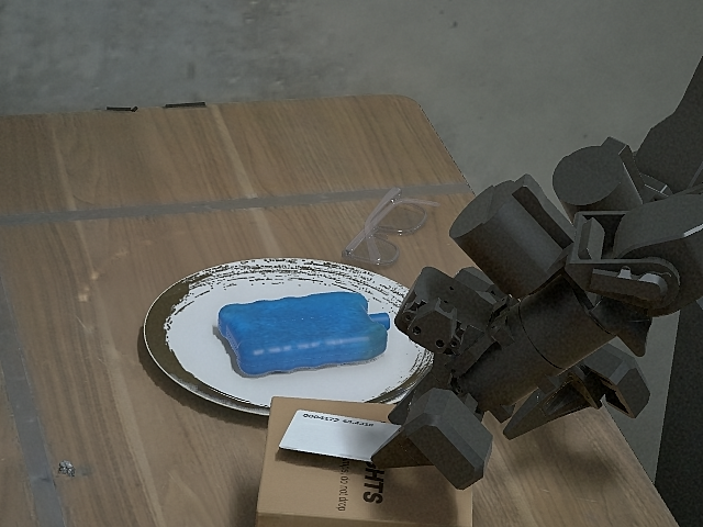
Q: Depth to the blue plastic freezer block at (258, 323), please.
A: Roughly 1.89 m.
Q: The white card at (344, 445) — depth?
A: Roughly 1.61 m.
Q: camera to the spot at pixel (524, 139) distance pls
A: Roughly 2.45 m.
Q: Identify whichever of the spot at pixel (419, 376) and the spot at pixel (654, 104) lies farther from the camera.
A: The spot at pixel (654, 104).
Q: I'd like to know the distance between the spot at pixel (654, 104) and the white card at (344, 445).
A: Roughly 0.98 m.
Q: Work out how far the blue plastic freezer block at (258, 323) is from the spot at pixel (693, 42).
A: Roughly 0.77 m.
